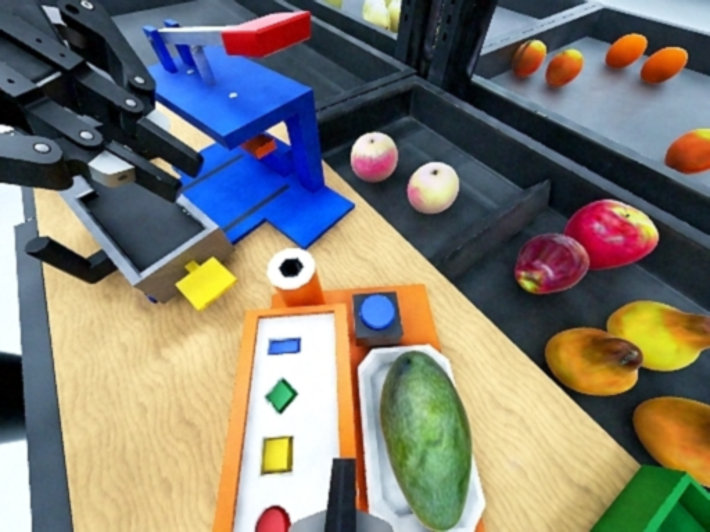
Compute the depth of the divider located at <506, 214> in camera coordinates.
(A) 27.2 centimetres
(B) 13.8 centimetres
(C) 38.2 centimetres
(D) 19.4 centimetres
(C) 38.2 centimetres
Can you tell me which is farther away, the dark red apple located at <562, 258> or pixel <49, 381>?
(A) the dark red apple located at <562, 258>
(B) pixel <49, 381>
(A) the dark red apple located at <562, 258>
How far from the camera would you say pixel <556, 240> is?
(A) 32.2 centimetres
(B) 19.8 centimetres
(A) 32.2 centimetres
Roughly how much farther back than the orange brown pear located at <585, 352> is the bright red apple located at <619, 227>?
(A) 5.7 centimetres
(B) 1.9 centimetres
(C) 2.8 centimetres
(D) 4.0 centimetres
(A) 5.7 centimetres
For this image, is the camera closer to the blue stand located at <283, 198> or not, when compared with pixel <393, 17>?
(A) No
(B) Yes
(B) Yes
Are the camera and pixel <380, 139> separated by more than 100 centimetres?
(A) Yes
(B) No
(B) No
